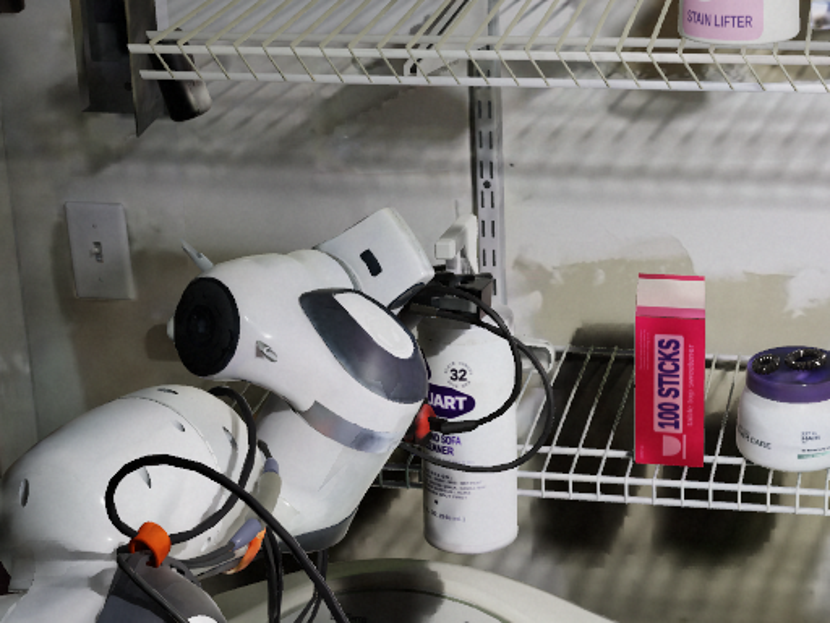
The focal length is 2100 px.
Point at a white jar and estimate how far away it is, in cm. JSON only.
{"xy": [778, 427], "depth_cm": 185.1}
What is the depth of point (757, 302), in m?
2.136
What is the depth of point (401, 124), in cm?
214.9
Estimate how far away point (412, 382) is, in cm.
143.8
